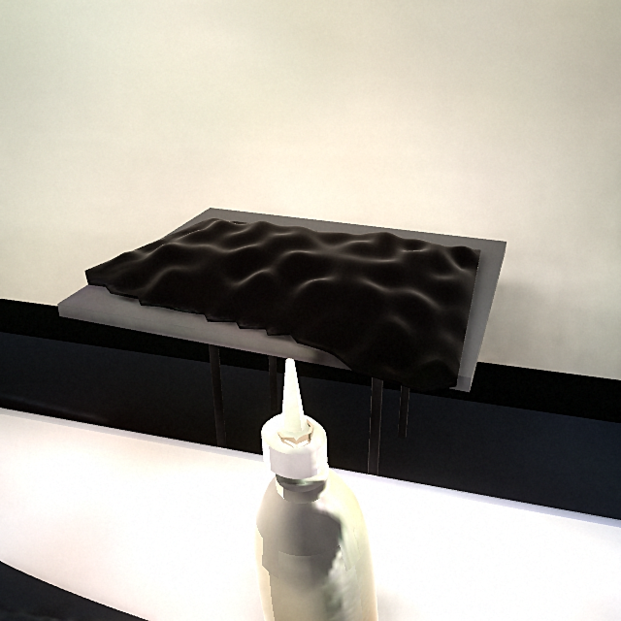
please estimate depth for the black rippled cloth at pixel (x=373, y=284)
Report lengths in metres. Answer in JSON.
=> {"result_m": 1.11}
Say whether the point at (x=277, y=237) is located less than 2 m from the camera that shot this. Answer in JSON.
=> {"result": true}
Which is closer to the camera if you compare the point at (x=285, y=392) and the point at (x=114, y=65)? Answer in JSON.
=> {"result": "point at (x=285, y=392)"}
What's the camera depth reading for the point at (x=435, y=81), in metres? Answer in JSON.
=> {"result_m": 1.48}
